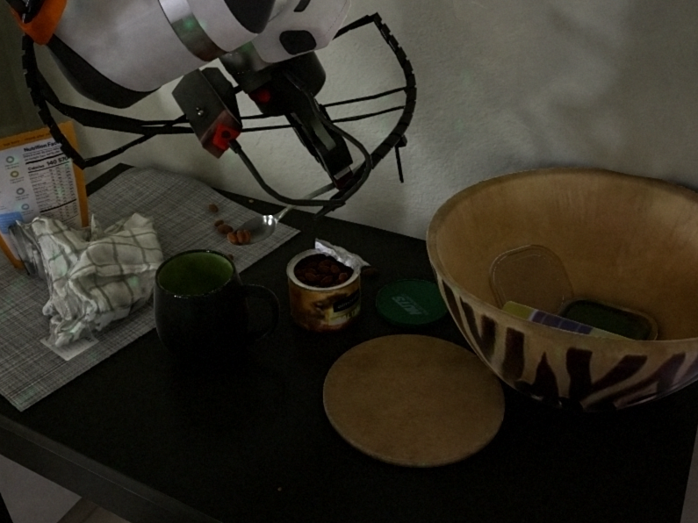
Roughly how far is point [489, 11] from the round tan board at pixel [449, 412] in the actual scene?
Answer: approx. 43.0 centimeters
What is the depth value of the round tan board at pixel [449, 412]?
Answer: approx. 76.1 centimeters
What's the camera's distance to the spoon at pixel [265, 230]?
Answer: approx. 81.4 centimeters
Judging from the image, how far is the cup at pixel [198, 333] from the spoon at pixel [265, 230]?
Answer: approx. 13.3 centimeters
